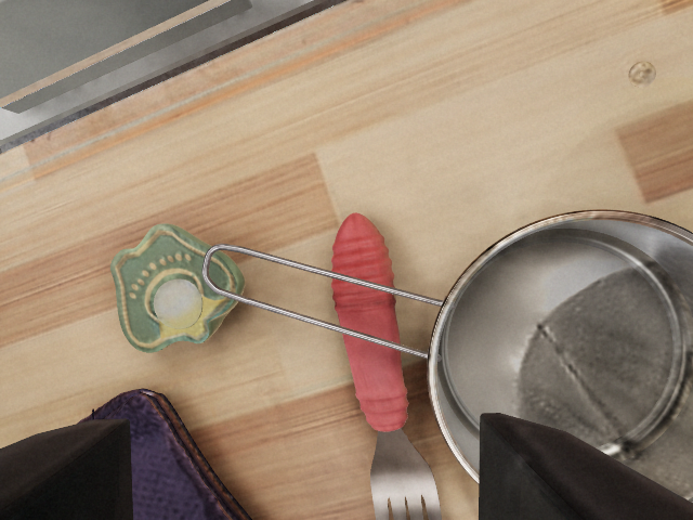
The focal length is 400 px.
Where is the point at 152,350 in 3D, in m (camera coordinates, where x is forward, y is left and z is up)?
(0.140, 0.068, -0.032)

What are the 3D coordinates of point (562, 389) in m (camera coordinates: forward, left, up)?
(0.146, -0.079, -0.047)

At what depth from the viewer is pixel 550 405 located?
147mm

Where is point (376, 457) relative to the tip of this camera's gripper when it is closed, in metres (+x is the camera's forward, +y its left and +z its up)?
(0.089, -0.017, -0.039)

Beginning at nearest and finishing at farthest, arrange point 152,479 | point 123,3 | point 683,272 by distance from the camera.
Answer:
1. point 683,272
2. point 152,479
3. point 123,3

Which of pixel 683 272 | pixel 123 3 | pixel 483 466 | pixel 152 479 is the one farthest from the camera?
pixel 123 3

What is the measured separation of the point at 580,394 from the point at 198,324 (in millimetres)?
138

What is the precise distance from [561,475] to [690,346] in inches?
5.24

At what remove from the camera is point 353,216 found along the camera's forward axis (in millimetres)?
146

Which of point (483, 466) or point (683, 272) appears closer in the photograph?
point (483, 466)

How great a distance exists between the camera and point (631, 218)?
0.114 metres

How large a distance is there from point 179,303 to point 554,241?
13.4 centimetres

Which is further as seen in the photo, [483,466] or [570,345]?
[570,345]

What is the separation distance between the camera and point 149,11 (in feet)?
1.391

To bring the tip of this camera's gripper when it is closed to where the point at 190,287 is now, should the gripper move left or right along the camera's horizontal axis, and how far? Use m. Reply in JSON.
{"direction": "left", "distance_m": 0.047}

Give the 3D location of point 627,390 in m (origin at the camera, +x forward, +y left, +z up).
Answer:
(0.144, -0.100, -0.047)

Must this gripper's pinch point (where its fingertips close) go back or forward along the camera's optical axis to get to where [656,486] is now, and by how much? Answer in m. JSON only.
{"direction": "back", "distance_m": 0.021}

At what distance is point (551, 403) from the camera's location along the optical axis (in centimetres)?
14.7

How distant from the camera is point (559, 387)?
14.6 cm

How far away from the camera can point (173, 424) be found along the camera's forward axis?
16.0 centimetres

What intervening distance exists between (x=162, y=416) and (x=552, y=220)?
0.507 feet

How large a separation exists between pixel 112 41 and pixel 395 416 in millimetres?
511

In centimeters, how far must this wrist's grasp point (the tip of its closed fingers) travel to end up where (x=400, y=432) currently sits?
9.2

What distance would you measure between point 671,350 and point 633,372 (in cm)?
1.5

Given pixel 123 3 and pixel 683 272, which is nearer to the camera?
pixel 683 272

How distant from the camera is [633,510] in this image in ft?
0.126

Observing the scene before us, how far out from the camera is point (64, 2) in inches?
14.84
